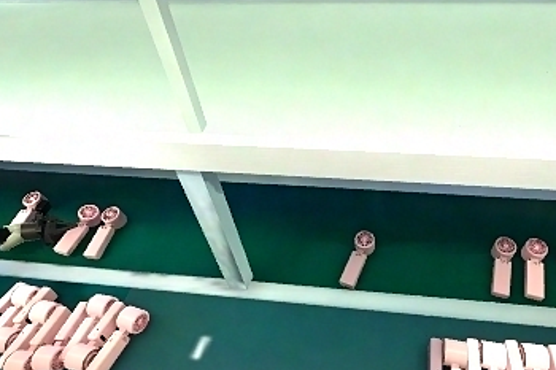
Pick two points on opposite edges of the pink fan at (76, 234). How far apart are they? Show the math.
Actual size ≈ 18.3 cm
Edges: (63, 255), (95, 206)
Size in pixels = √((95 − 63)² + (255 − 206)²) = 59 px
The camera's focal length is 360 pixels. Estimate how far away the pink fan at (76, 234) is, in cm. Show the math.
Distance = focal length × actual size ÷ size in pixels = 360 × 18.3 ÷ 59 = 111.7 cm
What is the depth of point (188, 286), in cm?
107.0
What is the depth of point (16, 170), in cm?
149.6
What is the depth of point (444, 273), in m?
1.08
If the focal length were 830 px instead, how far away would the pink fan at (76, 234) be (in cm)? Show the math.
Distance = focal length × actual size ÷ size in pixels = 830 × 18.3 ÷ 59 = 257.4 cm
